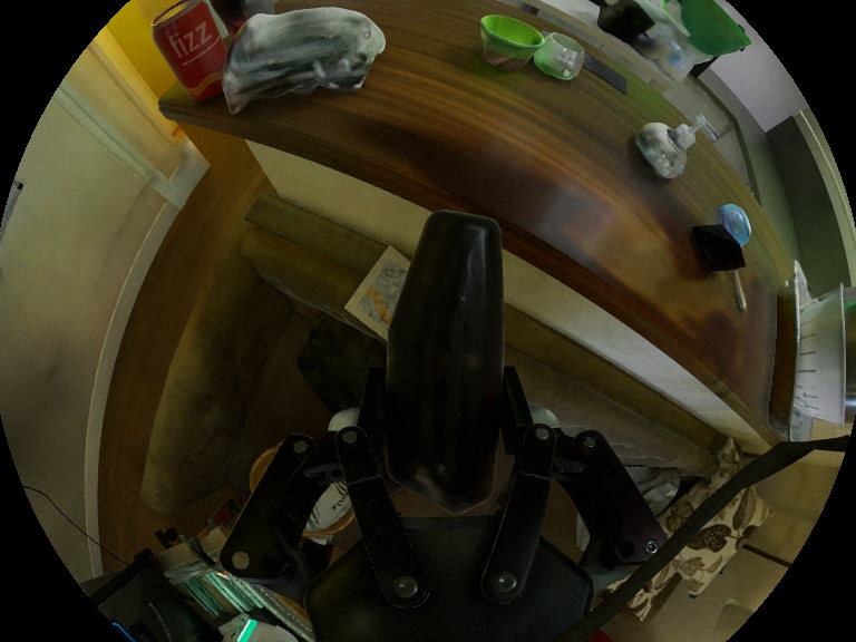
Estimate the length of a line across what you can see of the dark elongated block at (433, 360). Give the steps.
Physical size ≈ 5.0 cm
Endpoints: (386, 358), (503, 364)
Apparent size = √((503 − 386)² + (364 − 358)²) = 117 px
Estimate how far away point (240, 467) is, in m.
0.72
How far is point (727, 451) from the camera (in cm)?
60.3
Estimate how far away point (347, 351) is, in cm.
72.6
